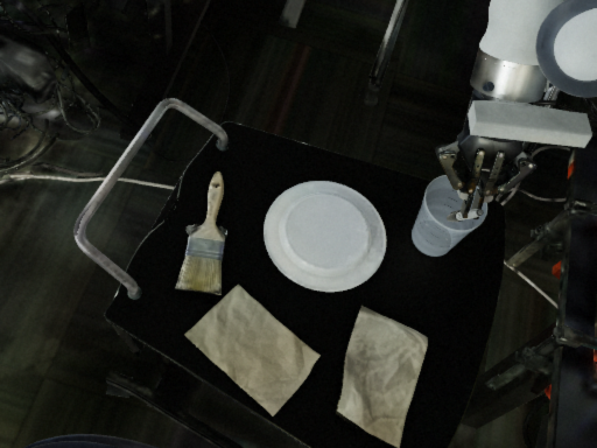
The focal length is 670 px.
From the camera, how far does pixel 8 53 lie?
1.864m

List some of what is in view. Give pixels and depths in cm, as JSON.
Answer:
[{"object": "paintbrush", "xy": [196, 279], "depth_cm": 94.9}, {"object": "white plate", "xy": [304, 225], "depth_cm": 101.3}, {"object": "beige rectangular sheet", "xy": [387, 347], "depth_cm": 94.1}]

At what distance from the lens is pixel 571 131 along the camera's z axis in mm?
739

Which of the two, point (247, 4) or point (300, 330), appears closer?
point (300, 330)

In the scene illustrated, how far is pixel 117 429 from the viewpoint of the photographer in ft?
4.962

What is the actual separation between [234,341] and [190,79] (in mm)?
1259

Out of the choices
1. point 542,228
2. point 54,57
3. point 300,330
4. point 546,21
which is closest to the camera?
point 546,21

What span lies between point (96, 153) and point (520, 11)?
54.09 inches

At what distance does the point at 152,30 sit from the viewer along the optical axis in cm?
191.1

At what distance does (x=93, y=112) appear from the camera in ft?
6.023

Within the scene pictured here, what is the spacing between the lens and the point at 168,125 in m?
1.918

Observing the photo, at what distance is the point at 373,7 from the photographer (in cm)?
225.0

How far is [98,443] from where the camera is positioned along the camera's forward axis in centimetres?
104.3

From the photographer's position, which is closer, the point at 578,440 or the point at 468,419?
the point at 578,440

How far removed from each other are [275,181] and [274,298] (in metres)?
0.199

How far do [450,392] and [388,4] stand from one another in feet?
5.448

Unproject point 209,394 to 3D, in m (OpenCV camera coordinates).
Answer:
(-0.211, 0.405, 1.576)

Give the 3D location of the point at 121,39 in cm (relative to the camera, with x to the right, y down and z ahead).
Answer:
(-54.3, -56.8, 204.4)
